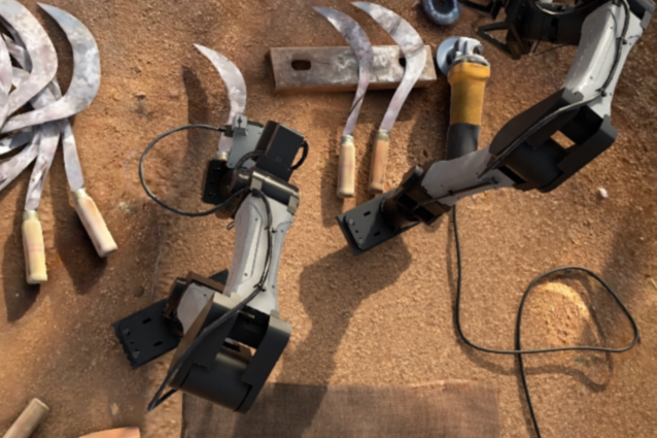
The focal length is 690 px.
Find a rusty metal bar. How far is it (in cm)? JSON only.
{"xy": [332, 64], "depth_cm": 129.4}
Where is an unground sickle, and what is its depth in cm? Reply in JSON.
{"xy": [238, 92], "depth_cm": 120.0}
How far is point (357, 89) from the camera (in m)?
1.30
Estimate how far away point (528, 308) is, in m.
1.38
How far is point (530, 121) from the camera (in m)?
0.86
